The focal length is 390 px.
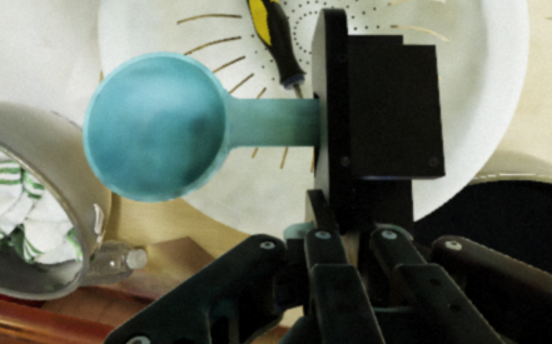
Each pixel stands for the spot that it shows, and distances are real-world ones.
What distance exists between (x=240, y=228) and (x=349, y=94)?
192mm

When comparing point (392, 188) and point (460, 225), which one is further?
point (460, 225)

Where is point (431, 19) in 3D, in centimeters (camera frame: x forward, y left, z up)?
(29.9, -12.0, 11.8)

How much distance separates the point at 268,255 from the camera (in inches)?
4.38

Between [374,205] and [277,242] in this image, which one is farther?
[374,205]

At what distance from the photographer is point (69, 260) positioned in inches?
20.13

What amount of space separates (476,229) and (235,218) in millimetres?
261

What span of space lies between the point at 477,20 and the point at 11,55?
489 mm

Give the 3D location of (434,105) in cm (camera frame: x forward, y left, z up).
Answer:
(15.3, -6.3, 2.6)

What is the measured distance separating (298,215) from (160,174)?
0.472 feet

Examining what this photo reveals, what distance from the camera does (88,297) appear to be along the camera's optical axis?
2.471 feet

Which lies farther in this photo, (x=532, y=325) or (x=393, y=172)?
(x=393, y=172)

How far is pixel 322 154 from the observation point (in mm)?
163

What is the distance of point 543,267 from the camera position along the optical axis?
1.220 ft

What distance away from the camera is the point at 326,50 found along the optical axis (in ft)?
0.510

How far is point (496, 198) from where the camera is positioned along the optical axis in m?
0.390

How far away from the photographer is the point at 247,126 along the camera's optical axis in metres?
0.171
